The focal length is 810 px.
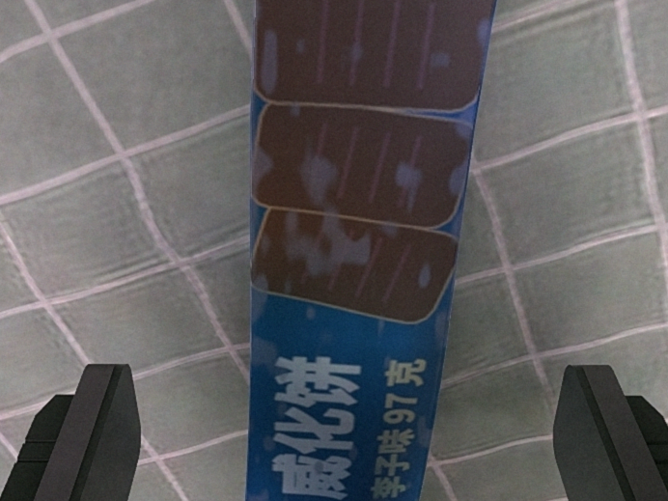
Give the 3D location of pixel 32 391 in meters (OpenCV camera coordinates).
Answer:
(-0.103, 0.048, 0.279)

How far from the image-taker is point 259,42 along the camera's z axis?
165mm

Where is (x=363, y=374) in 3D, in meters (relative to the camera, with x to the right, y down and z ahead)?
(0.008, 0.033, 0.216)

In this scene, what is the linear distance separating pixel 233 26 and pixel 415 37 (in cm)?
6.5

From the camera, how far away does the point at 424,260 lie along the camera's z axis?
7.66 inches

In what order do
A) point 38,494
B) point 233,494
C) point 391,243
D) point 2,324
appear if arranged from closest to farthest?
1. point 38,494
2. point 391,243
3. point 2,324
4. point 233,494

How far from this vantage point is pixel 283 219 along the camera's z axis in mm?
190

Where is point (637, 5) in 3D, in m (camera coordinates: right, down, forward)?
(0.078, -0.063, 0.207)

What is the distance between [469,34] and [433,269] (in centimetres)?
5.9

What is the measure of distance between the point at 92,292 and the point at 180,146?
0.192ft

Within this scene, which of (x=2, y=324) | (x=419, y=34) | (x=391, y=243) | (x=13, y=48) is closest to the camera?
(x=419, y=34)

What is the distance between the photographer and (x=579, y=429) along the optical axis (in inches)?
5.40

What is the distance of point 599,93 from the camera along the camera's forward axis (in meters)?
0.222

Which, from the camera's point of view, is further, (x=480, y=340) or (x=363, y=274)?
(x=480, y=340)

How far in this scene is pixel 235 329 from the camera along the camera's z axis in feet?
0.865

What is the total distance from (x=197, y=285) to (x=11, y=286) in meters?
0.059

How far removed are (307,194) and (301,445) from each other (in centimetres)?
8.3

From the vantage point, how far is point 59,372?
274 mm

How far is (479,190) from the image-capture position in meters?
0.238

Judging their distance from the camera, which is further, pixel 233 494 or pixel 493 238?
pixel 233 494

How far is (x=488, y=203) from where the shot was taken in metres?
0.240

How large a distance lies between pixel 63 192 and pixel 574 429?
0.527ft
